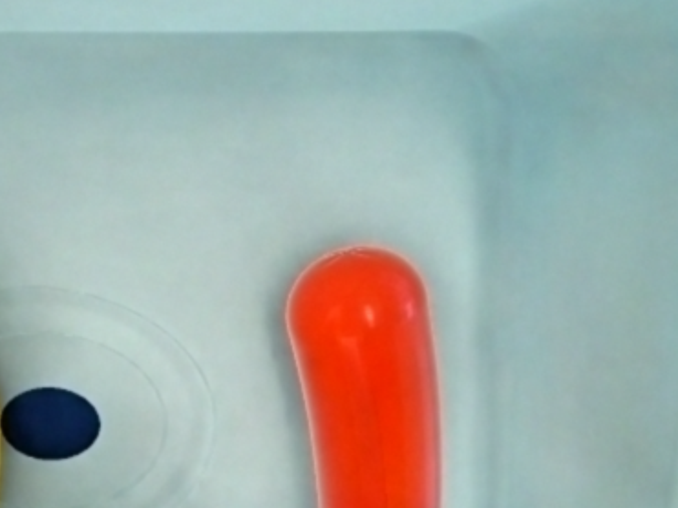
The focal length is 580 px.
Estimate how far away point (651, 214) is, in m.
0.09
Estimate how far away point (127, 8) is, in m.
0.07
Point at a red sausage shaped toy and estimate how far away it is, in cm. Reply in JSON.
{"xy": [390, 450], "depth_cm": 10.9}
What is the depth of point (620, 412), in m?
0.10
